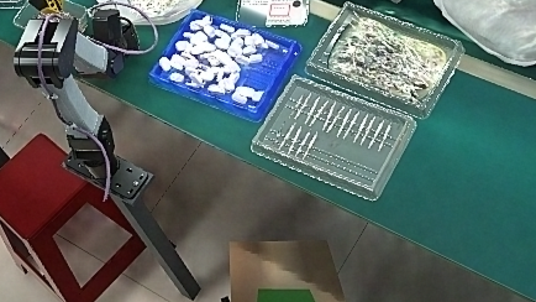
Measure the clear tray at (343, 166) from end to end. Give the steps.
Physical size ≈ 30.1 cm
Opposite edges: (271, 110), (398, 162)
Size in pixels = √((398 − 271)² + (162 − 110)²) = 137 px
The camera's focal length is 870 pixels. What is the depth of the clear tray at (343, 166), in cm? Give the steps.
Depth = focal length × physical size ÷ size in pixels = 870 × 30.1 ÷ 137 = 191.1 cm
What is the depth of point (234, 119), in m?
1.95
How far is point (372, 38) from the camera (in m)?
1.98
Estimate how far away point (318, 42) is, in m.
2.02
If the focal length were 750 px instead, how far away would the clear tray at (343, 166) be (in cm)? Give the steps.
Depth = focal length × physical size ÷ size in pixels = 750 × 30.1 ÷ 137 = 164.8 cm
